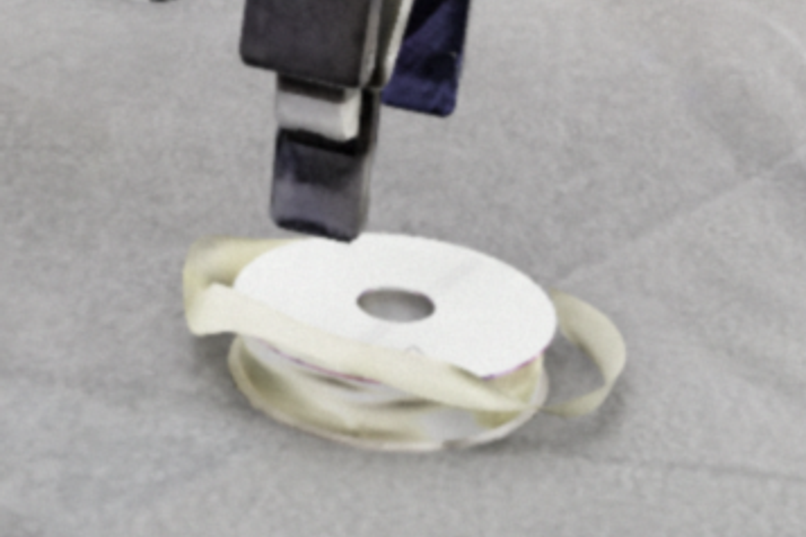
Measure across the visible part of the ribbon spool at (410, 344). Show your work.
True size ≈ 10.1 cm
Endpoints: (233, 344), (622, 344)
Size in the image = 622 - 233 = 389 px
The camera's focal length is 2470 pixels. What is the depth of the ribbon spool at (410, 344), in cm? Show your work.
Distance = focal length × true size / size in the image = 2470 × 10.1 / 389 = 64.1 cm
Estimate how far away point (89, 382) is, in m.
0.616
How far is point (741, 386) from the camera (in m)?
0.663
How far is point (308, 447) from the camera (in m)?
0.602
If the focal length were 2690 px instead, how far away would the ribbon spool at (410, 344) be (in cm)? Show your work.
Distance = focal length × true size / size in the image = 2690 × 10.1 / 389 = 69.8 cm
